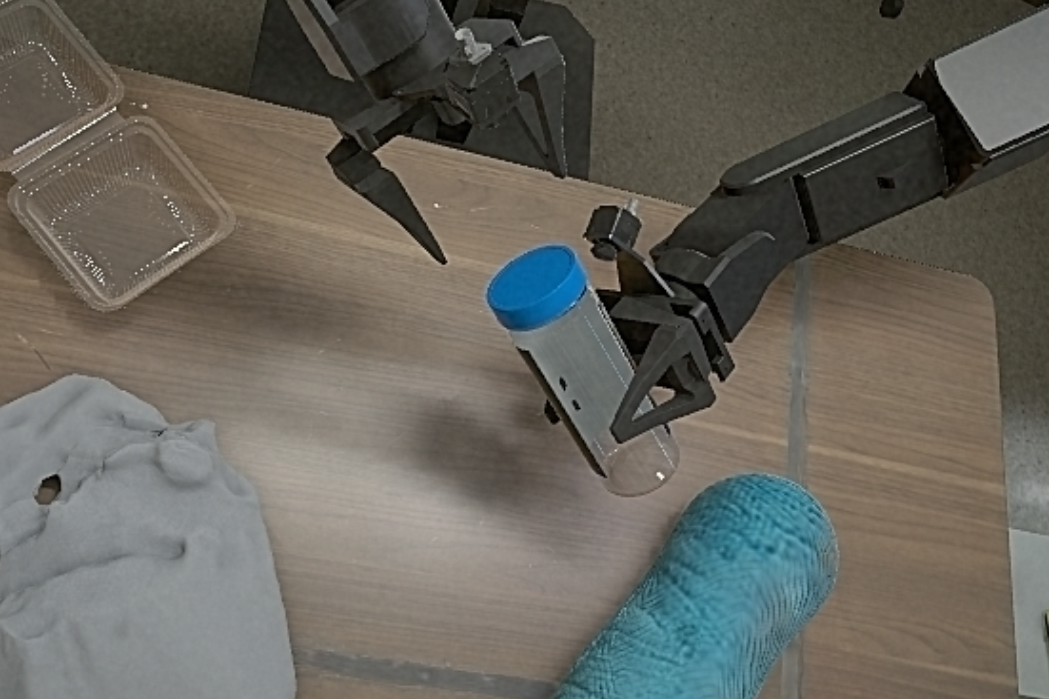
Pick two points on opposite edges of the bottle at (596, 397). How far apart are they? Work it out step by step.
Physical size ≈ 5.5 cm
Opposite edges: (560, 418), (632, 378)
Size in pixels = √((632 - 560)² + (418 - 378)²) = 82 px
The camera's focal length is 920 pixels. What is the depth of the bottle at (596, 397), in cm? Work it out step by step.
Distance = focal length · physical size / size in pixels = 920 · 5.5 / 82 = 61.7 cm
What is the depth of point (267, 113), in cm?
83.7
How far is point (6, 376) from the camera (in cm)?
71.8
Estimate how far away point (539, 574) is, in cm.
75.7
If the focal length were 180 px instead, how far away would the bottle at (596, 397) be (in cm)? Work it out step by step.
Distance = focal length · physical size / size in pixels = 180 · 5.5 / 82 = 12.1 cm
